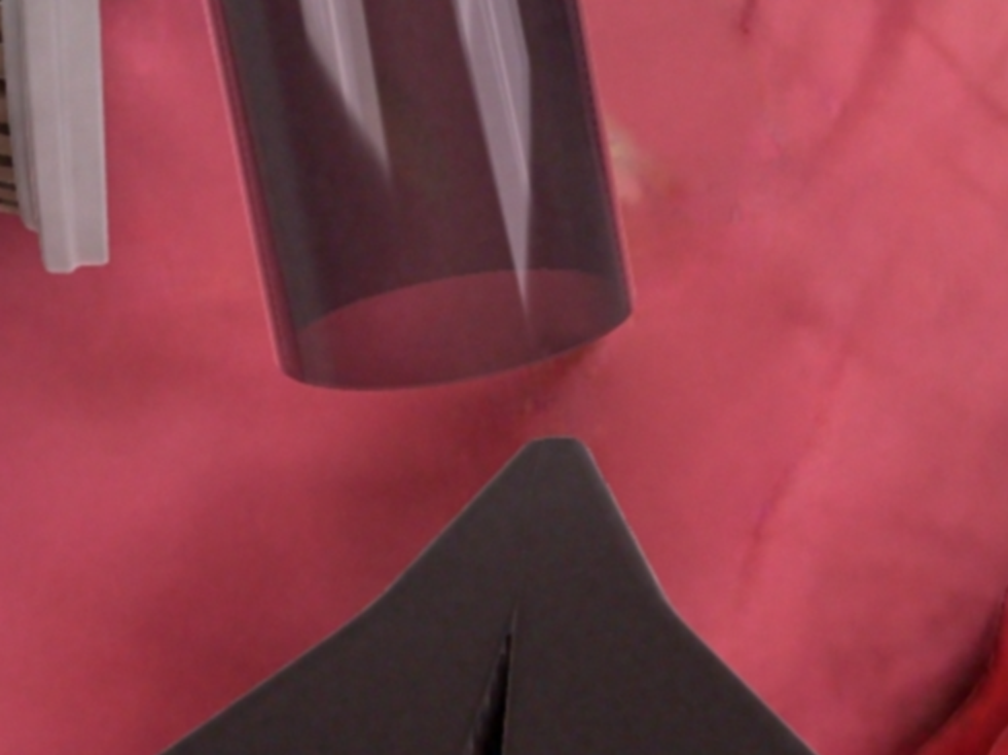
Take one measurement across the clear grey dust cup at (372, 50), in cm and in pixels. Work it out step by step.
Actual size ≈ 4.6 cm
Opposite edges: (218, 77), (586, 13)
Size in pixels = √((586 - 218)² + (77 - 13)²) = 374 px
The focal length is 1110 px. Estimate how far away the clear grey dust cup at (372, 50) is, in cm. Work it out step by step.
Distance = focal length · actual size / size in pixels = 1110 · 4.6 / 374 = 13.7 cm
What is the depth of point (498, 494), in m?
0.07
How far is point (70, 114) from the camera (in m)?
0.11
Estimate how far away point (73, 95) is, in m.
0.11
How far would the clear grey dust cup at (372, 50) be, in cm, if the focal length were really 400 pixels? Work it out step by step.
Distance = focal length · actual size / size in pixels = 400 · 4.6 / 374 = 4.9 cm
